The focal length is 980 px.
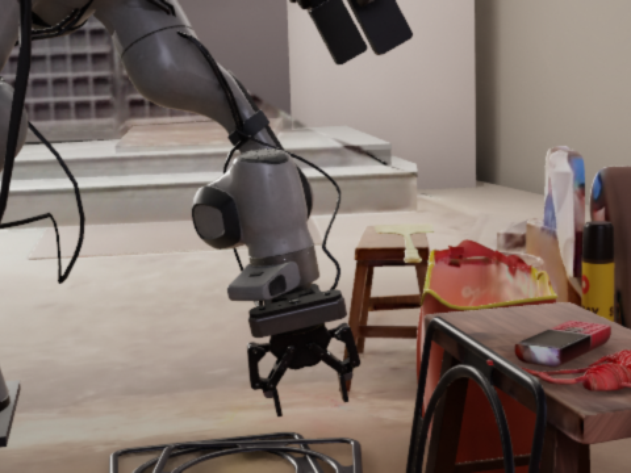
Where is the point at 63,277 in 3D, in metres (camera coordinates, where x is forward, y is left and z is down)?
(1.207, 0.306, 0.050)

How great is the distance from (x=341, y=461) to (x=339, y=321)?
1061mm

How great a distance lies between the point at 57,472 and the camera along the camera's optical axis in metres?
1.569

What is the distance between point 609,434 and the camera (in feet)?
2.644

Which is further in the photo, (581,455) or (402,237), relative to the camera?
(402,237)

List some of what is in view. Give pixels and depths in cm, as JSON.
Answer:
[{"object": "yellow cylindrical container", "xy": [598, 243], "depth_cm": 201.6}, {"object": "mobile phone", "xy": [558, 338], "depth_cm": 97.0}]

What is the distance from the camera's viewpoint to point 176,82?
134.5 centimetres

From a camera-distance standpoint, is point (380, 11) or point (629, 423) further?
point (629, 423)

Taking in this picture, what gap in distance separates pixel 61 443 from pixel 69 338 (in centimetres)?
83.9

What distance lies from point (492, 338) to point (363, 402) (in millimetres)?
898

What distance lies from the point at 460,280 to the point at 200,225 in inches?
21.48

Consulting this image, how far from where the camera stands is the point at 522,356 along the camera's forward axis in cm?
95.5

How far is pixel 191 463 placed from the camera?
5.065ft

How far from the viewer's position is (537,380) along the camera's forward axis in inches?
34.06

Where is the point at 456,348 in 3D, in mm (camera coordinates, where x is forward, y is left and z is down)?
(1076, -155, 123)

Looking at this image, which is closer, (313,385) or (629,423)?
(629,423)

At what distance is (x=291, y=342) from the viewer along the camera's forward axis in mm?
1312

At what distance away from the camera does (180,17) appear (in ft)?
4.482
